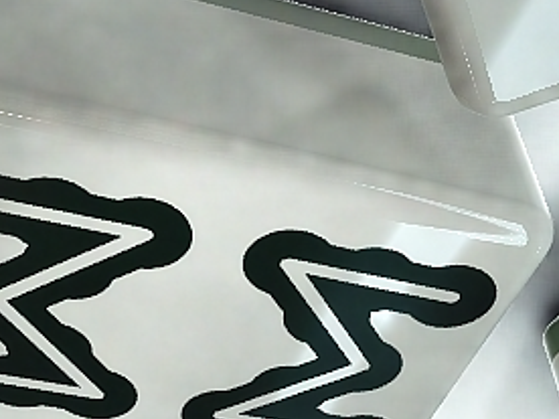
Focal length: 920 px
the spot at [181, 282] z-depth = 6 cm
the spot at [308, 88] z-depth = 6 cm
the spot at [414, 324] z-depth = 6 cm
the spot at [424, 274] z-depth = 6 cm
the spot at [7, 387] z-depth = 7 cm
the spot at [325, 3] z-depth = 7 cm
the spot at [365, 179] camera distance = 6 cm
